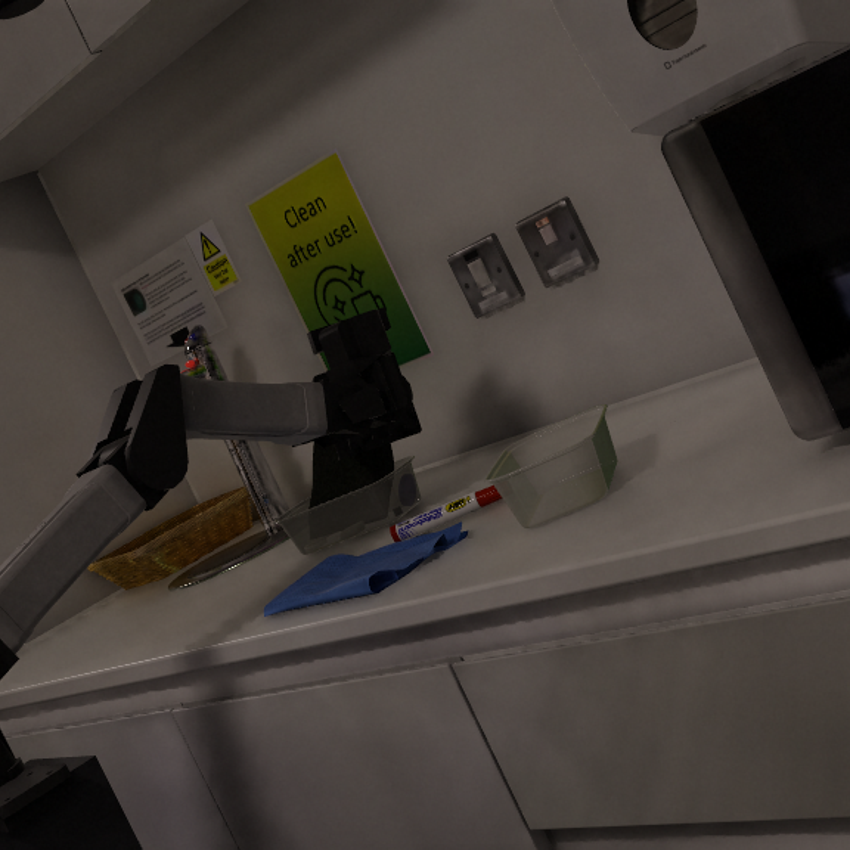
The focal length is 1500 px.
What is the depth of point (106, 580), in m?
2.298
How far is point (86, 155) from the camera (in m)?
2.293
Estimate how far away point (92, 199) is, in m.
2.326
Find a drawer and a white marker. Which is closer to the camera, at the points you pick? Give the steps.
Drawer: at (672, 728), depth ≈ 110.9 cm
White marker: at (428, 523), depth ≈ 153.7 cm
Depths: 110.9 < 153.7
Closer: drawer
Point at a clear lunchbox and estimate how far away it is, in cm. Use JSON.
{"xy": [562, 458], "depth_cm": 128.3}
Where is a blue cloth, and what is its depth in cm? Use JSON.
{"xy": [323, 576], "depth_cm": 150.3}
